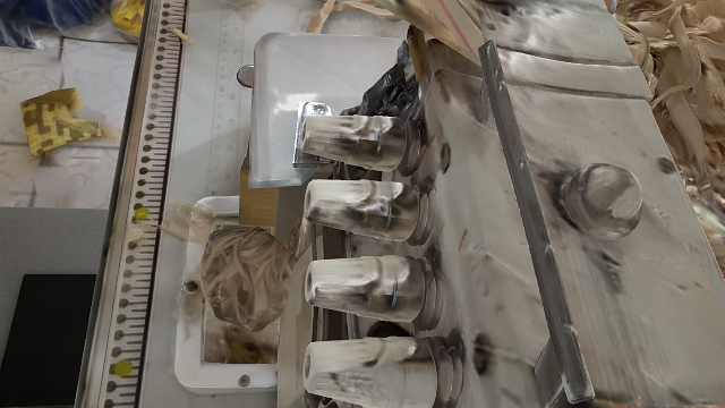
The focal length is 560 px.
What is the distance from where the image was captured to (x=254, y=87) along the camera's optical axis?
336 millimetres

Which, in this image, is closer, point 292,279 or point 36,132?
point 292,279

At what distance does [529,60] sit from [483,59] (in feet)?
0.161

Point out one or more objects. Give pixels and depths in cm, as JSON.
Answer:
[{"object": "yellow checked cloth", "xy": [49, 124], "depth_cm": 119.8}, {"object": "long beige strap", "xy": [329, 7], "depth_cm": 49.5}]

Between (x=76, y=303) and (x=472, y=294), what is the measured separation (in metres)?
0.842

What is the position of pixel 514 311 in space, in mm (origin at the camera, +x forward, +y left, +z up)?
(168, -46, -32)

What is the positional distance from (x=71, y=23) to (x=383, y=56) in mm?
1260

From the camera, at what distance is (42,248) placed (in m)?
0.902

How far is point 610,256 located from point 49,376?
0.844 metres

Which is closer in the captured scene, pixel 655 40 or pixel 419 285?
pixel 419 285

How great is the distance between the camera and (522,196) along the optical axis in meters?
0.163

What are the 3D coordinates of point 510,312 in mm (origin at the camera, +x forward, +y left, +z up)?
(167, -44, -32)

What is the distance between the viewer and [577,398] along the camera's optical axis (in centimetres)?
13.4

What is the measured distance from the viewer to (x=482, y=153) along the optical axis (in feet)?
0.645

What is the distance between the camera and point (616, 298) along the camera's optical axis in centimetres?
17.9

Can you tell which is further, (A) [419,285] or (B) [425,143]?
(B) [425,143]

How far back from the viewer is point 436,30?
198 millimetres

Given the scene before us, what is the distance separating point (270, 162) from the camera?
309 millimetres
